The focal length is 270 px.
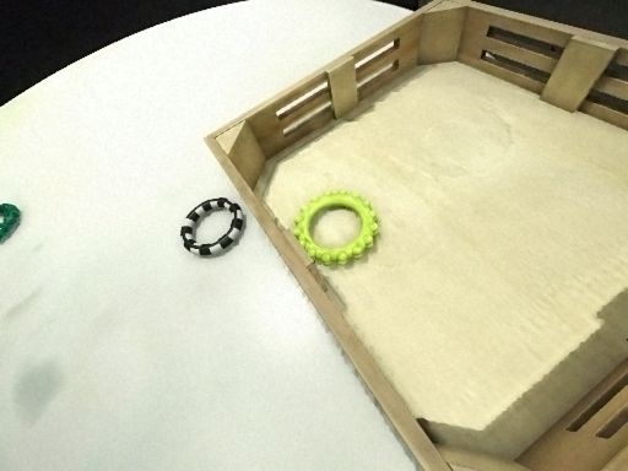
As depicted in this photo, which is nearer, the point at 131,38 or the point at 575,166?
the point at 575,166

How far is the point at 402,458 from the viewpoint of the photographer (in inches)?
5.65

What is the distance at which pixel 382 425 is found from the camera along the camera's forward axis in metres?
0.152

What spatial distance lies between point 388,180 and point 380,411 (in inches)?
6.70

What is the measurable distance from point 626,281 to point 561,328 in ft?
0.165

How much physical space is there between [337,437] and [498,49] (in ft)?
1.128

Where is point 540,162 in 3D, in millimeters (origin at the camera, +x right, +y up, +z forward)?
(177, 57, 211)

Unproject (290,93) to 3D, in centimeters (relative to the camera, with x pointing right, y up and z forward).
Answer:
(-2.2, 12.8, 24.3)

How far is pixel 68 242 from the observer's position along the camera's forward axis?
11.29 inches

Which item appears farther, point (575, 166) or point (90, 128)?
point (90, 128)

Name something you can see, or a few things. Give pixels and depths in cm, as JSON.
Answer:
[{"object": "dark green ring", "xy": [4, 229], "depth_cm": 30.9}, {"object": "light green ring", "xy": [358, 205], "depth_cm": 21.5}]

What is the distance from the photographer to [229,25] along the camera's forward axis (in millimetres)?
484

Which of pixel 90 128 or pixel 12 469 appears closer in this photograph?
pixel 12 469

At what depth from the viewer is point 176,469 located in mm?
163

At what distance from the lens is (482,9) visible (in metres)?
0.243

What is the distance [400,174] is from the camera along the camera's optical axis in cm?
23.4

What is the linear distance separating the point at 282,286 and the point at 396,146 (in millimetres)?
165

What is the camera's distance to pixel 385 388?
11.6 cm
